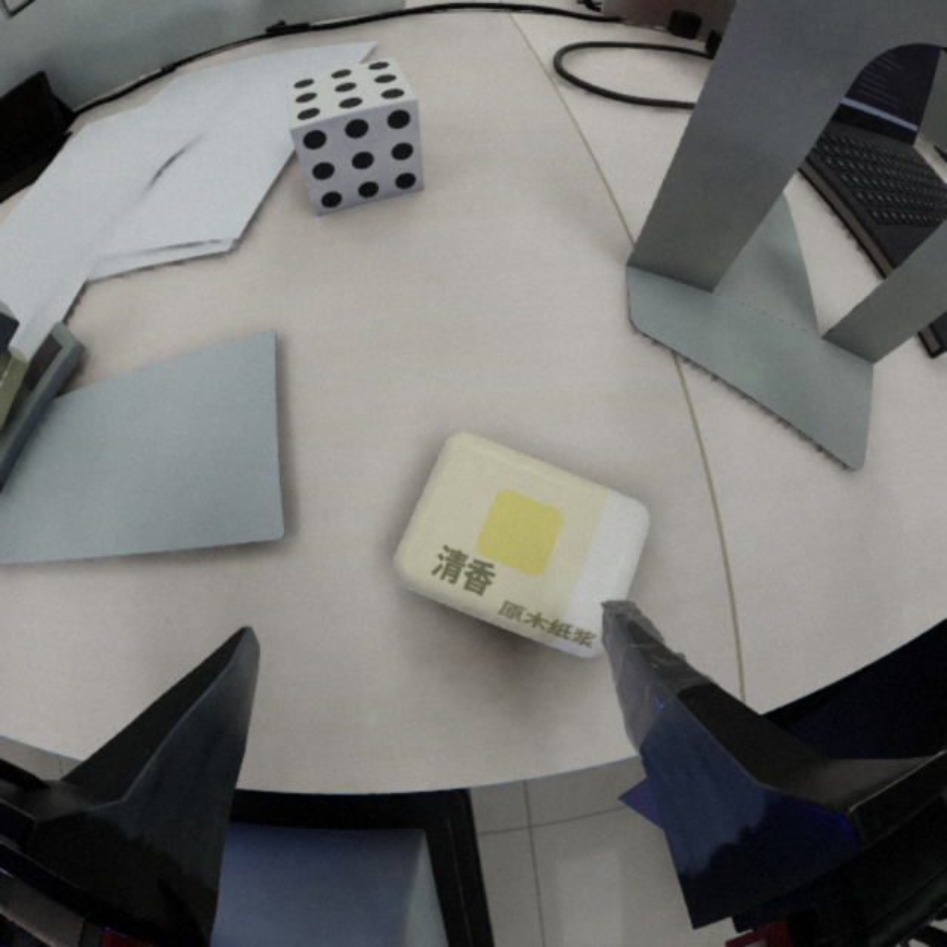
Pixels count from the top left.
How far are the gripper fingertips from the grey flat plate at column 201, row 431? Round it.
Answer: Roughly 13 cm.
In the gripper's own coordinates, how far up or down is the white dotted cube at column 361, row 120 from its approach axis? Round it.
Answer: Up: 14 cm.
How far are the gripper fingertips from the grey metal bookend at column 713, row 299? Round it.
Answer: Roughly 20 cm.
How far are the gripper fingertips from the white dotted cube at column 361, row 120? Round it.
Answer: Roughly 20 cm.
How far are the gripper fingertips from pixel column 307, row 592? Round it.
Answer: Roughly 7 cm.
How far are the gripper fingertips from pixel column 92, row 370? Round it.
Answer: Roughly 22 cm.
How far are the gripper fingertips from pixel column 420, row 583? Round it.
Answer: Roughly 3 cm.
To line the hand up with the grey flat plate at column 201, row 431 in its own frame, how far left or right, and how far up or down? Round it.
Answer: Left: 9 cm; up: 2 cm.
